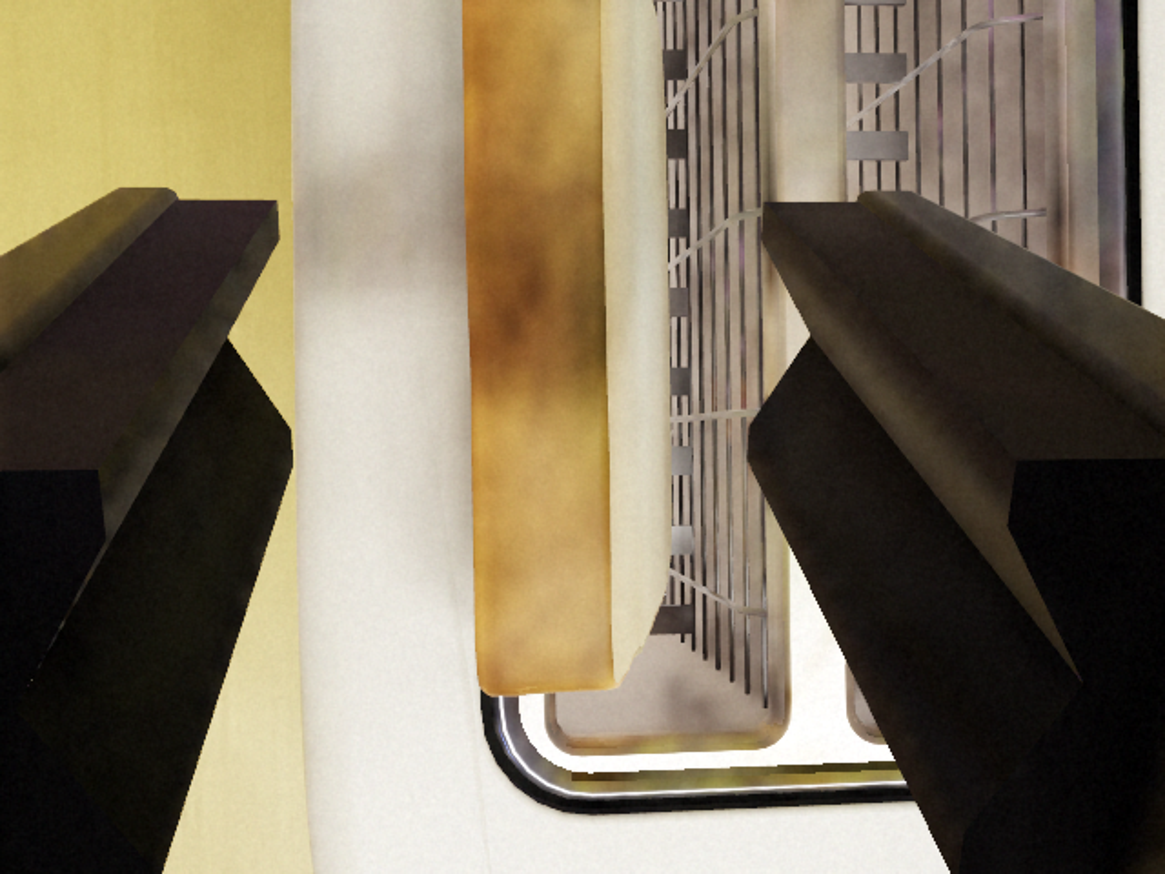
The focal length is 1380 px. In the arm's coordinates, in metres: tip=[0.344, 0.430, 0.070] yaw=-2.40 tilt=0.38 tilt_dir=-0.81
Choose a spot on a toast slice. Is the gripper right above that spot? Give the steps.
Toast slice: at (603, 124)
Where the gripper would land: (515, 360)
Gap right in the image ~ 0.010 m
Gap up in the image ~ 0.025 m
Image right, in the arm's axes = (cos(yaw), sin(yaw)) = (cos(-2.40), sin(-2.40)) = (-0.737, -0.675)
Image up, in the arm's axes = (-sin(yaw), cos(yaw)) = (0.675, -0.737)
Move = gap right * image right + gap up * image up = 0.010 * (-0.737, -0.675) + 0.025 * (0.675, -0.737) = (0.010, -0.025) m
New position = tip + move = (0.344, 0.430) + (0.010, -0.025) = (0.354, 0.405) m
Length of the move = sqrt(0.010**2 + (-0.025)**2) = 0.027 m
Lined up (within 0.02 m)? 0.027 >= 0.02, so no
